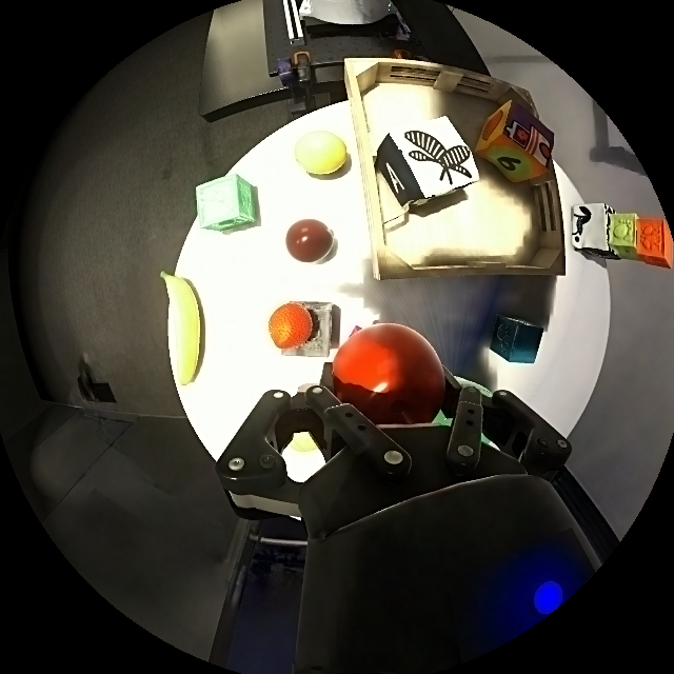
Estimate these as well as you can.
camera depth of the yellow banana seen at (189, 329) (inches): 11.2
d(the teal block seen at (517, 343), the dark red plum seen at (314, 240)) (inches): 11.3
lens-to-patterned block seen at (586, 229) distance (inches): 8.3
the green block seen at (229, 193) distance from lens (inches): 8.5
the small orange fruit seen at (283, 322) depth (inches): 8.4
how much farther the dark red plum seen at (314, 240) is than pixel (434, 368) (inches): 4.3
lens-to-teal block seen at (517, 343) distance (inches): 10.2
